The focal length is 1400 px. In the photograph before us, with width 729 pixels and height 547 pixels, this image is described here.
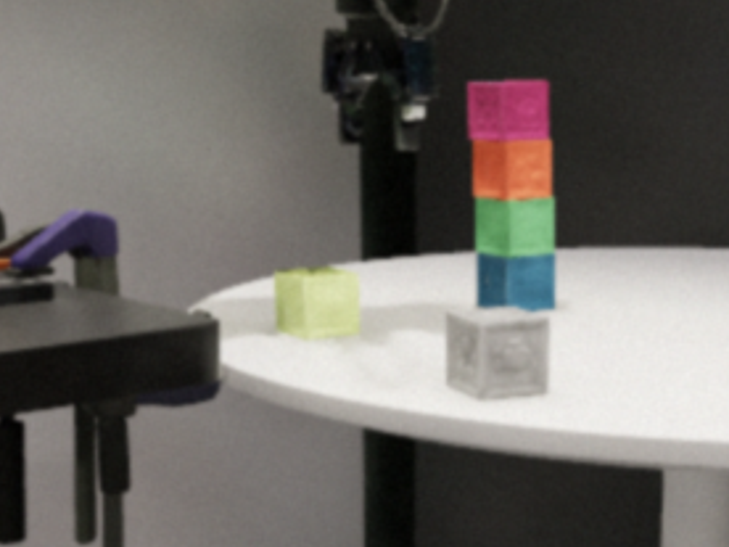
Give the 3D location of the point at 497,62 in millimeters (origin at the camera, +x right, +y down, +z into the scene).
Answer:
(231, -365, 2410)

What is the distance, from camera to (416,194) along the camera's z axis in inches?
102.78

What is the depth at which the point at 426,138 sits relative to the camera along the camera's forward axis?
8.442 feet

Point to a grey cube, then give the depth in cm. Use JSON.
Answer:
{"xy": [503, 352], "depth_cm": 95.4}

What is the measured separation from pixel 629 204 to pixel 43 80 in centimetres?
93.1

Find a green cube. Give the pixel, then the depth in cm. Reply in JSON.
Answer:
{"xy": [526, 239], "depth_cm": 130.1}

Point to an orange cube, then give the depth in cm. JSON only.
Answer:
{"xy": [532, 159], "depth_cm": 128.8}

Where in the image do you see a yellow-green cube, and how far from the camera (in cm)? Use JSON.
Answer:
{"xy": [318, 302], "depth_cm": 118.4}

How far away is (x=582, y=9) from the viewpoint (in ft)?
7.377

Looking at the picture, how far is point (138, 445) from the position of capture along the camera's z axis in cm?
231.1

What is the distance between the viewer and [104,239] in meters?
1.002

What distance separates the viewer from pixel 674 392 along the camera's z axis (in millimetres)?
975

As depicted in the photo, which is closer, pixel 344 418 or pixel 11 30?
pixel 344 418

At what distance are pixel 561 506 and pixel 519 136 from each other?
1.244m

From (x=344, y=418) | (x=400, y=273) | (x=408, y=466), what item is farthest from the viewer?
(x=408, y=466)

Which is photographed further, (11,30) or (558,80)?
(558,80)

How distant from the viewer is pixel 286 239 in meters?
2.459

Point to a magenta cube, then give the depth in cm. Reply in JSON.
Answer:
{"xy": [489, 107], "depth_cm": 128.1}

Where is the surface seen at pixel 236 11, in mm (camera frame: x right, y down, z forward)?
(-215, -439, 2344)

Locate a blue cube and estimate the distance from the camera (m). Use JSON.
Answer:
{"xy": [534, 289], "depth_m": 1.314}

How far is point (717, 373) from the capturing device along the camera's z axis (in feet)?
3.395

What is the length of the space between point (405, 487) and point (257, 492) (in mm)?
354

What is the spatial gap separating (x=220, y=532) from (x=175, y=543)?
90mm
